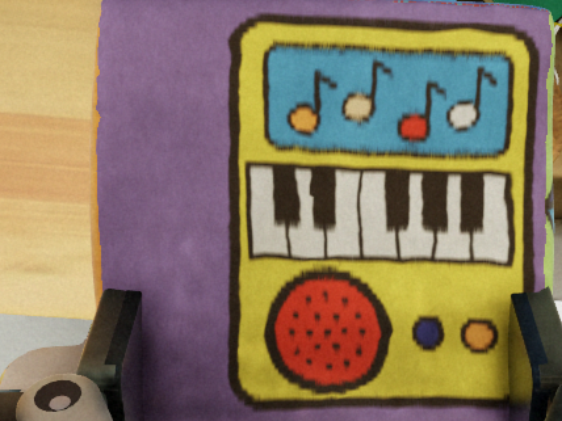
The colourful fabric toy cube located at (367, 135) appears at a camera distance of one hundred fifty-six millimetres.
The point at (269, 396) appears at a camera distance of one hundred sixty-two millimetres.
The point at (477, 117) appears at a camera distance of one hundred fifty-five millimetres.
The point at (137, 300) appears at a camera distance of one hundred fifty-nine millimetres.
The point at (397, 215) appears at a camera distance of one hundred fifty-eight millimetres.
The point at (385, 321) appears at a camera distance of one hundred fifty-nine millimetres.
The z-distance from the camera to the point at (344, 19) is one hundred fifty-four millimetres.
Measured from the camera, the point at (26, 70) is three hundred five millimetres away.
